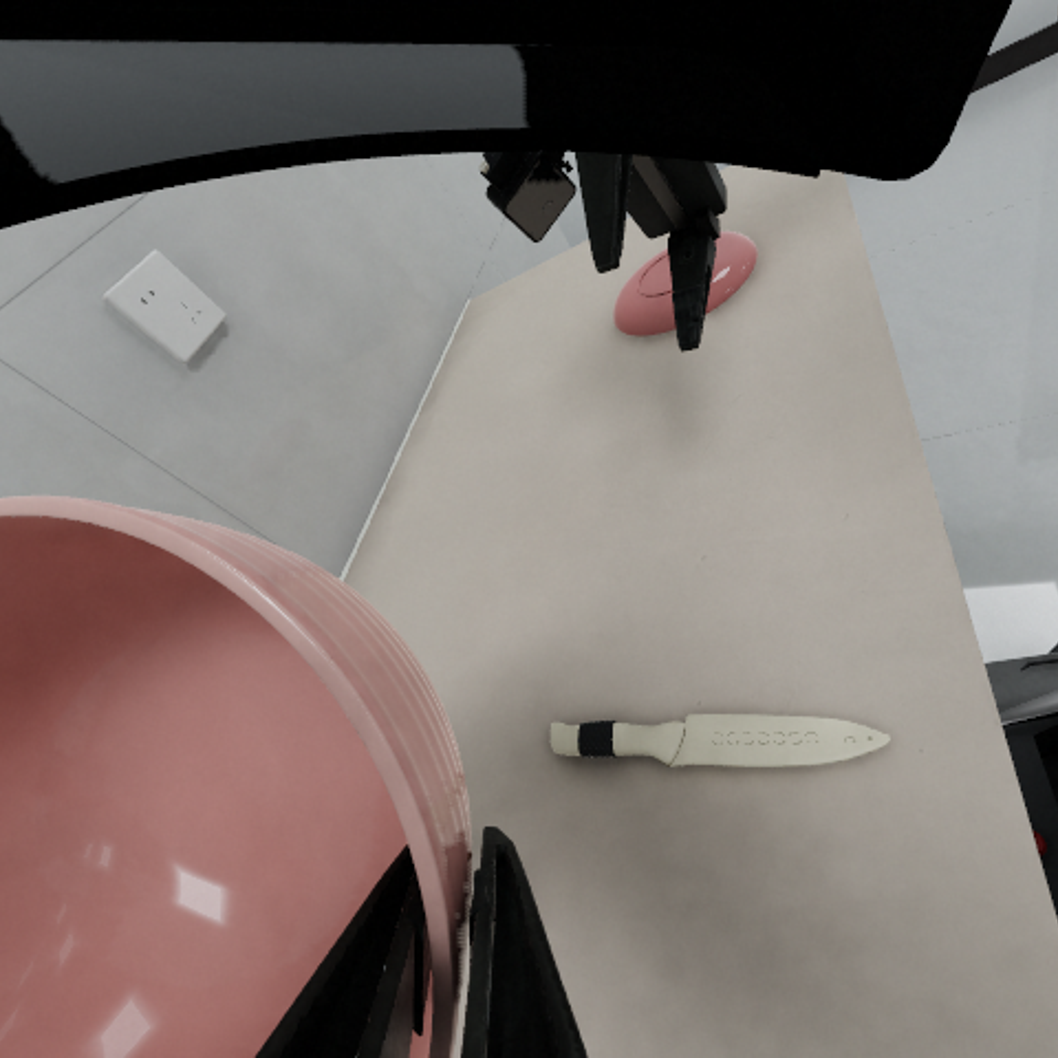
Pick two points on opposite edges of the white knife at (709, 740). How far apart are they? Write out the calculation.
Actual size ≈ 19.5 cm
Edge pixels: (551, 740), (888, 740)
Size in the image = 888 − 551 = 337 px
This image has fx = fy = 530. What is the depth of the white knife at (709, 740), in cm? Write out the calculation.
Distance = focal length × actual size / size in the image = 530 × 19.5 / 337 = 30.7 cm
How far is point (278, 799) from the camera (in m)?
0.160
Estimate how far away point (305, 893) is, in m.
0.154
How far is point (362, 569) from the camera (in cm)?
66.4
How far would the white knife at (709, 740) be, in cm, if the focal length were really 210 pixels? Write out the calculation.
Distance = focal length × actual size / size in the image = 210 × 19.5 / 337 = 12.2 cm
